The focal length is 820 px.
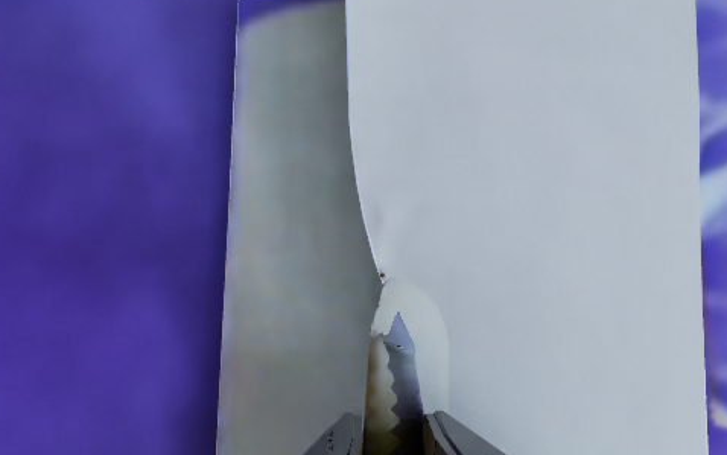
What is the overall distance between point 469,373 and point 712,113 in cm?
9.2

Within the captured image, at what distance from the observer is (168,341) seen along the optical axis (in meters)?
0.178

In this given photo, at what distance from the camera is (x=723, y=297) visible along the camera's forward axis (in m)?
0.173

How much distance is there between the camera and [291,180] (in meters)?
0.170

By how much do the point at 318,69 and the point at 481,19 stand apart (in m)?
0.057

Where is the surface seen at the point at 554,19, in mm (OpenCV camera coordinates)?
(28, -31, 120)

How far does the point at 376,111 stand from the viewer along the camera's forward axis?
0.122 m

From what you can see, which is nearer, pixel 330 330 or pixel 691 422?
pixel 691 422

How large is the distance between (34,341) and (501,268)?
0.113 m

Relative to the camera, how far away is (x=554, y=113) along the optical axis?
4.70 inches

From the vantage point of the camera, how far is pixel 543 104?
0.392ft

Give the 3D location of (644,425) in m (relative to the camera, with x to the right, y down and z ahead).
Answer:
(0.040, 0.028, 0.116)

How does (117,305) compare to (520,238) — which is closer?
(520,238)

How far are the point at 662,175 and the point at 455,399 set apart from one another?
44 millimetres

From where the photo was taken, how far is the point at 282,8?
0.172 meters

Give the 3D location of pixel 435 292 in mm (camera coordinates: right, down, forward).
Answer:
(11, 10, 121)

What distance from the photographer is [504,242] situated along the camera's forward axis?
12.0 centimetres

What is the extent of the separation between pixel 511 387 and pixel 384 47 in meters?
0.054

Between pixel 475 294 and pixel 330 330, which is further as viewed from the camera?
pixel 330 330

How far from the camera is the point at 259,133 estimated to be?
0.171m

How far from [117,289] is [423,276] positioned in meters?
0.087
